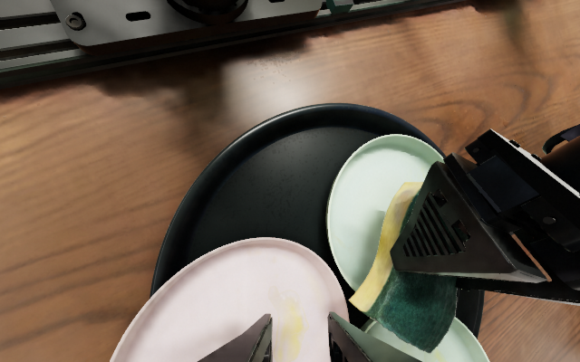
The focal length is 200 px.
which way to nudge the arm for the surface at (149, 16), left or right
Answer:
left
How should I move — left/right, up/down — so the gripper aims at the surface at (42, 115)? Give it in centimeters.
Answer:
left by 19.2; up by 12.8
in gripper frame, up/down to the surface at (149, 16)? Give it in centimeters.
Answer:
up by 20.1
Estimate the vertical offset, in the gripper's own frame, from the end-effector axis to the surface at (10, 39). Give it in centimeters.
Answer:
up by 17.4
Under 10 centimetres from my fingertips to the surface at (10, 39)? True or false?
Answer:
false
